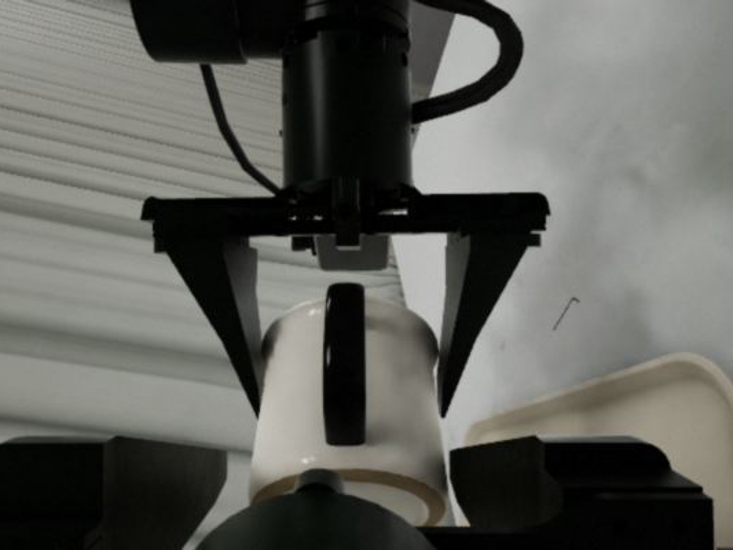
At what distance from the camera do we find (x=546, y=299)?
361 mm

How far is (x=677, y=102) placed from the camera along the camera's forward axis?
0.895 feet

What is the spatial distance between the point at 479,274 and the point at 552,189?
220mm

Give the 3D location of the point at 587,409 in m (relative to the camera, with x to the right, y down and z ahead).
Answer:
(0.126, 0.077, 0.291)

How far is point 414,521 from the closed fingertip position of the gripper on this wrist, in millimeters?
37

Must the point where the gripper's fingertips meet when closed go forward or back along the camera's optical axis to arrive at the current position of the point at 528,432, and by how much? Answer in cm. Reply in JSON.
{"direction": "forward", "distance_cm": 15.5}

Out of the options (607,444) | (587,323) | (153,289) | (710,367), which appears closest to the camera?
(607,444)

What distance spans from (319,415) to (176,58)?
0.163 metres

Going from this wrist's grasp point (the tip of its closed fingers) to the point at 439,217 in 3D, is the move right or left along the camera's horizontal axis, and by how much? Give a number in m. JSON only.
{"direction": "right", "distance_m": 0.042}

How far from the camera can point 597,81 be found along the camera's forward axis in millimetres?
351

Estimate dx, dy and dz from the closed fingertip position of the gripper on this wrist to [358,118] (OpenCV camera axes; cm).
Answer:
(0.7, -13.0, 0.6)

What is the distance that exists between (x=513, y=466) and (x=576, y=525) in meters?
0.031

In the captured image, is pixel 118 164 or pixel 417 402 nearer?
pixel 417 402

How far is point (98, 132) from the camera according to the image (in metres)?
0.964

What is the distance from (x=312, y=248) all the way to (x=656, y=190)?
7.61 inches

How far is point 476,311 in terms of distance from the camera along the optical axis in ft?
0.659

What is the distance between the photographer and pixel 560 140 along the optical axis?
1.262ft

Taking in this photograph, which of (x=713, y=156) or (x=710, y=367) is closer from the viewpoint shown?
(x=710, y=367)

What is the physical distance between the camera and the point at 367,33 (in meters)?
0.210

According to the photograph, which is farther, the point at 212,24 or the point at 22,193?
the point at 22,193

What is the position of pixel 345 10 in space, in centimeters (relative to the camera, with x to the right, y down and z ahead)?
(-0.8, -10.3, 19.7)

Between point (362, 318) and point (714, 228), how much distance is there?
0.588 feet

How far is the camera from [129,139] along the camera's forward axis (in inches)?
38.41

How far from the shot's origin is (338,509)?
0.281 feet

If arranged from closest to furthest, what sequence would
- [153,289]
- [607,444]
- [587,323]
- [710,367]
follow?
[607,444], [710,367], [587,323], [153,289]

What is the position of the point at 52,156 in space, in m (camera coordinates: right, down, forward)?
(-0.521, -0.197, 0.836)

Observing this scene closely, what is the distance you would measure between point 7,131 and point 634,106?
0.974 metres
